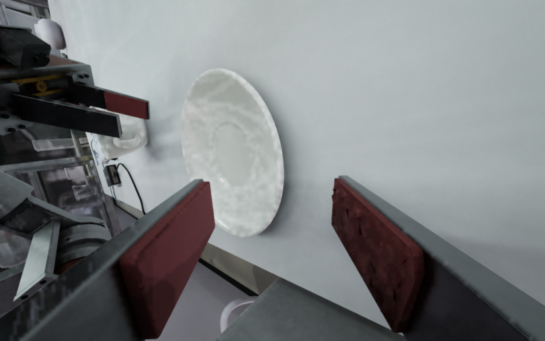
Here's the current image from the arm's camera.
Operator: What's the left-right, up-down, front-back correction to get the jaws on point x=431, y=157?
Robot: In the tool frame, point x=431, y=157 is offset from the fingertips by 7.3 centimetres to the right, 1.7 centimetres up and 1.1 centimetres forward.
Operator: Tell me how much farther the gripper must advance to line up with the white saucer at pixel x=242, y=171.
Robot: The fingertips would draw even with the white saucer at pixel x=242, y=171 after a forward move of 9.5 centimetres.
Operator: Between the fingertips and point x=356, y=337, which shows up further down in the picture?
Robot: In the picture, point x=356, y=337 appears further down.
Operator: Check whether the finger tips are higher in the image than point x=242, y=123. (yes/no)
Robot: No.
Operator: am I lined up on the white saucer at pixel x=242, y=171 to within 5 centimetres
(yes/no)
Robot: Yes
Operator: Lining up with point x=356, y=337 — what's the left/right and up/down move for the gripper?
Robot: The lateral and vertical move bringing the gripper in line with point x=356, y=337 is 5.8 centimetres to the right and 11.0 centimetres down.
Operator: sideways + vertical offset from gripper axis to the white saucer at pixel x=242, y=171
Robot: In the tool frame, pointing the fingers straight at the white saucer at pixel x=242, y=171 calls for a shift of 2.7 centimetres to the left and 1.4 centimetres down.
